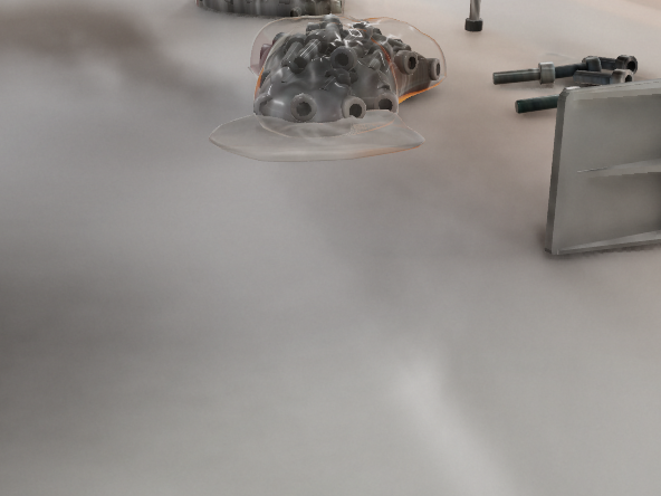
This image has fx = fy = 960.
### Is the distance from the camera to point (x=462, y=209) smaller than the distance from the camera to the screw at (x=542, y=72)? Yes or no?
yes

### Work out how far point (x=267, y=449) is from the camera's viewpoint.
About 18.8 cm from the camera.

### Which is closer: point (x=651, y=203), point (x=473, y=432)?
That's point (x=473, y=432).

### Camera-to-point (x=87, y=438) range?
It's about 19.0 cm away.

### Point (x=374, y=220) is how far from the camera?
I'd estimate 28.8 cm.

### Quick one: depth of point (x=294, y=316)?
Estimated at 23.5 cm.

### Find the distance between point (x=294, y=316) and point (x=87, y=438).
Best guess: 6.3 cm.

